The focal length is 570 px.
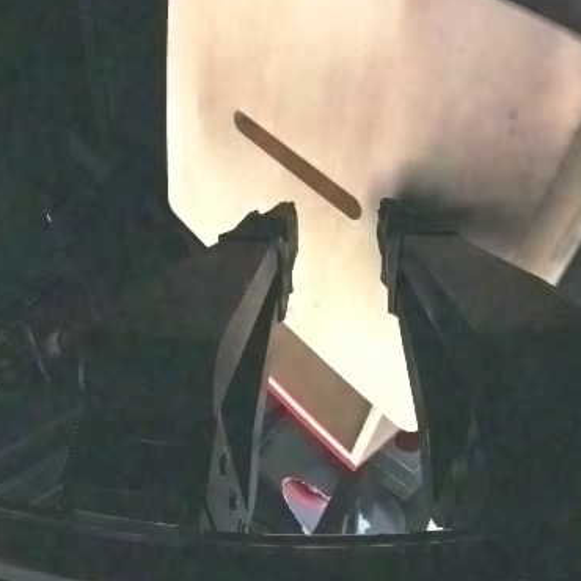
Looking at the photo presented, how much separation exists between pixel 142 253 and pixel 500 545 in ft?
1.413

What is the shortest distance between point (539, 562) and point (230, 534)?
38 millimetres

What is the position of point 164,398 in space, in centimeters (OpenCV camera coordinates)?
(-1.7, 1.5, 7.5)

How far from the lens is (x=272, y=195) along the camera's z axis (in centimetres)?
18.8

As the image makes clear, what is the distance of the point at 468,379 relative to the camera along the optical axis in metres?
0.079

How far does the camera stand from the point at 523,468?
0.223 ft

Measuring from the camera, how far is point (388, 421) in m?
0.250

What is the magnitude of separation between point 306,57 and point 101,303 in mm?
357

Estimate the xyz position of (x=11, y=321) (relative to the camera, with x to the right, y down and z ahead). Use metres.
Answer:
(-0.219, 0.032, 0.416)

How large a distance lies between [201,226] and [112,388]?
17.1 centimetres

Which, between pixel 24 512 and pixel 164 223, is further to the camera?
pixel 164 223

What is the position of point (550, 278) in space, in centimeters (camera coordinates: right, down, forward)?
(11.5, -0.2, 23.7)

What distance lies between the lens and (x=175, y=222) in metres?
0.439

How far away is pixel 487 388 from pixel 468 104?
0.224 ft

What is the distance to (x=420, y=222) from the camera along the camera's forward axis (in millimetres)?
125

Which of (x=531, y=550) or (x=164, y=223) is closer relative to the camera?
(x=531, y=550)

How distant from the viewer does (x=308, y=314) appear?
20.7 cm

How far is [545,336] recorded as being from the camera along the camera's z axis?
7.4 centimetres

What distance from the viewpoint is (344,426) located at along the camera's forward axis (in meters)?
0.279

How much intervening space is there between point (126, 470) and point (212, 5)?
0.148m
